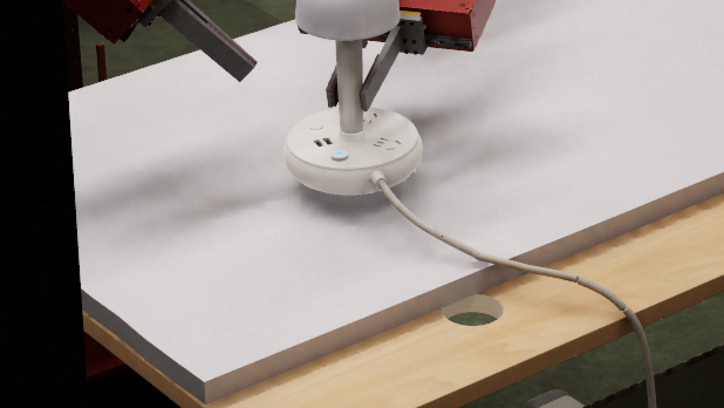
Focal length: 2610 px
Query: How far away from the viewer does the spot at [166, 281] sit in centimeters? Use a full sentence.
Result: The camera's distance to the spot at [166, 281] comes out to 215 cm.
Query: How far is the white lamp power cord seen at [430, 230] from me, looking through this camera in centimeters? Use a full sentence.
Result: Looking through the camera, the white lamp power cord seen at [430, 230] is about 216 cm away.
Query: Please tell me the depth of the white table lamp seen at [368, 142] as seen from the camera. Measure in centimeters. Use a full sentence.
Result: Relative to the camera, the white table lamp seen at [368, 142] sits at a depth of 224 cm.
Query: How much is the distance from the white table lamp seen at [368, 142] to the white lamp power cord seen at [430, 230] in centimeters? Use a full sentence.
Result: As the crow flies, the white table lamp seen at [368, 142] to the white lamp power cord seen at [430, 230] is 12 cm.
